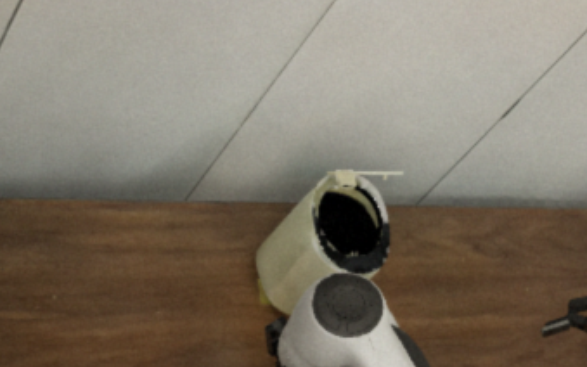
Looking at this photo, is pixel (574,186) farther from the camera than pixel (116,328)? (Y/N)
Y
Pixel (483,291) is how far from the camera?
approx. 2.01 metres
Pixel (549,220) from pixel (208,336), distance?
approx. 0.69 metres
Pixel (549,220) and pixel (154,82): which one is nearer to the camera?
pixel (154,82)
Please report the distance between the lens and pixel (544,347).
approx. 2.01 metres
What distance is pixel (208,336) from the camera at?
approx. 1.75 metres
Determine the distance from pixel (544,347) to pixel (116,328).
approx. 0.68 metres
